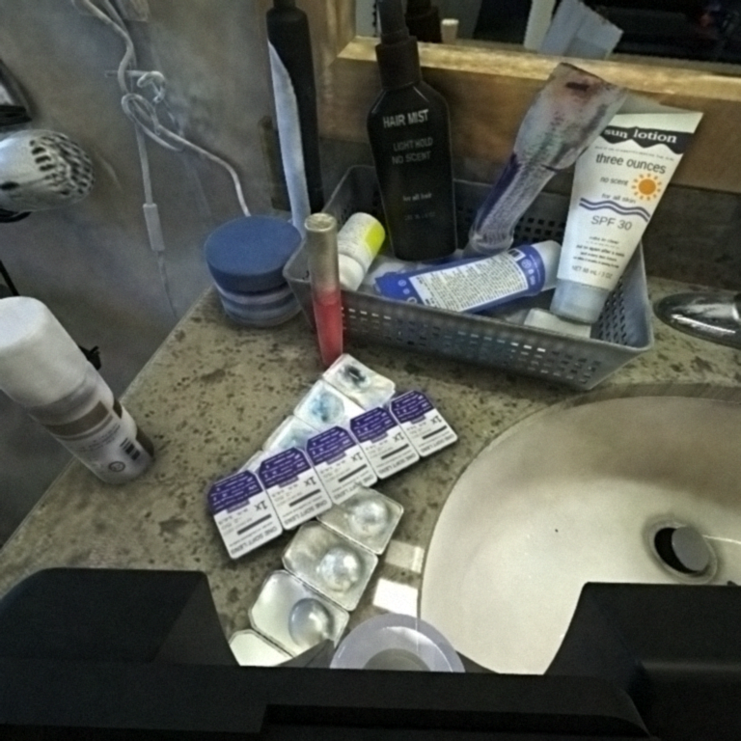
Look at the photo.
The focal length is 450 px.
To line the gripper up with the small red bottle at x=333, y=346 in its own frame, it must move 4.8 centimetres up.
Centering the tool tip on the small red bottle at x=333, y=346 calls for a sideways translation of 3.4 centimetres to the left.
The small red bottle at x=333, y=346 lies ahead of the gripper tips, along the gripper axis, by 18.5 centimetres.
